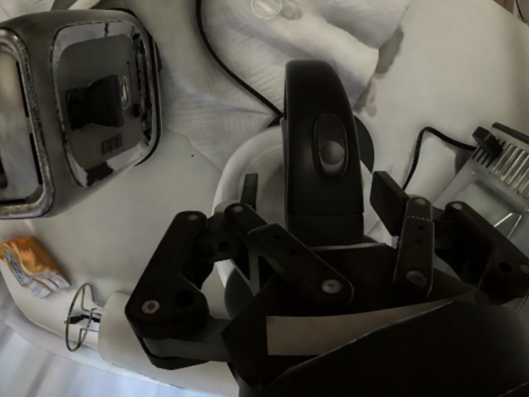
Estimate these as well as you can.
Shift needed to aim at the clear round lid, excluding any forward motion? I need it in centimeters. left 2.0 and up 12.2
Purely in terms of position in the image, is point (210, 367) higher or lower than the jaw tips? Lower.
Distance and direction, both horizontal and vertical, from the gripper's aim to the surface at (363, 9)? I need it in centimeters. right 6.6 and up 12.2
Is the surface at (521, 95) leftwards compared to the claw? No.
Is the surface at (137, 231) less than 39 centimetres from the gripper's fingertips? Yes.
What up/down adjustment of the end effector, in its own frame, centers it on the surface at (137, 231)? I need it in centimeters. down 15.2
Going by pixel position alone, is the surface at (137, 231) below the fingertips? Yes.
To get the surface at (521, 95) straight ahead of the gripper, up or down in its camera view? up
